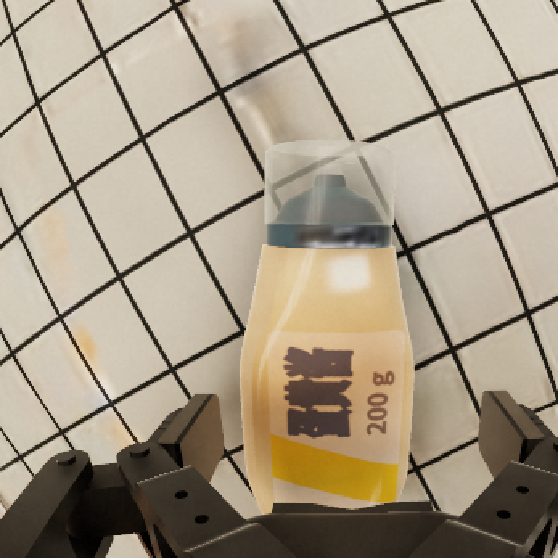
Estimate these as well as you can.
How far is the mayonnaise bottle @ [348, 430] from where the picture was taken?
0.154 meters
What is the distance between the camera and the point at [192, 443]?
0.117 meters
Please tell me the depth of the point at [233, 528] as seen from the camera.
0.065 meters
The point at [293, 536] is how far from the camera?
0.070 meters
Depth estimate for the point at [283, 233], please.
0.147 meters
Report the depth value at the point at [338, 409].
0.154 meters
